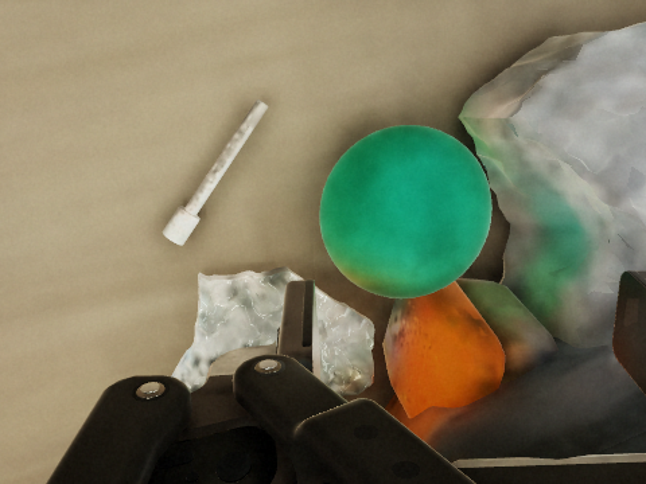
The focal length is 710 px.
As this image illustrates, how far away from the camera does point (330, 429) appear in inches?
3.72

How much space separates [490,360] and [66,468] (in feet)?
0.537

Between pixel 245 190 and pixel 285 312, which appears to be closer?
pixel 285 312

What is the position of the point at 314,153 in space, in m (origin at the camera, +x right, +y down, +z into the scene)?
(-0.003, -0.031, 0.249)

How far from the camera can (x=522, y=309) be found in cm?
25.8

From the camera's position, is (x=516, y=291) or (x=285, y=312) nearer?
(x=285, y=312)

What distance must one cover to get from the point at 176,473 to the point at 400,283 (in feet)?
0.422

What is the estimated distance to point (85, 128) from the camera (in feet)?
0.738

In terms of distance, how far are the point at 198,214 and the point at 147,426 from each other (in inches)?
5.78

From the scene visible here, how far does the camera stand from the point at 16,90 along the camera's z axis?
0.216 metres

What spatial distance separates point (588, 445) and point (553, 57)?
128 mm

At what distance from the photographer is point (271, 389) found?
0.112 meters

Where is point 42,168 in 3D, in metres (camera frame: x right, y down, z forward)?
(-0.088, -0.023, 0.225)

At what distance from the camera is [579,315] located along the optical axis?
24.3 cm

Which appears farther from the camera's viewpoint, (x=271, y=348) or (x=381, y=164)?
(x=381, y=164)

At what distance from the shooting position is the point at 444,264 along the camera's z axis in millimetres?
227

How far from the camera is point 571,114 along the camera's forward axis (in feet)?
0.721
